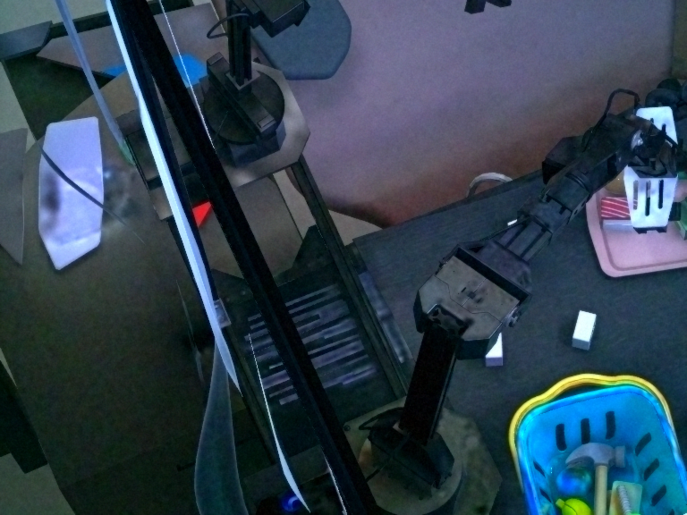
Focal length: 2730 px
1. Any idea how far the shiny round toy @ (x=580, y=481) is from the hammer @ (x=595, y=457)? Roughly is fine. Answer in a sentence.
The segment joining the shiny round toy @ (x=580, y=481) and the hammer @ (x=595, y=457) has a length of 4 cm.
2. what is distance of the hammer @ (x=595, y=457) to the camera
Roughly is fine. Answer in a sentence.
From the lens, the hammer @ (x=595, y=457) is about 331 cm away.
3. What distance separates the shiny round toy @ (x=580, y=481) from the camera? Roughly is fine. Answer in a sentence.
Relative to the camera, the shiny round toy @ (x=580, y=481) sits at a depth of 329 cm.
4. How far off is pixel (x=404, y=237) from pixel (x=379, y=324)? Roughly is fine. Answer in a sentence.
The distance of pixel (x=379, y=324) from pixel (x=404, y=237) is about 13 cm.
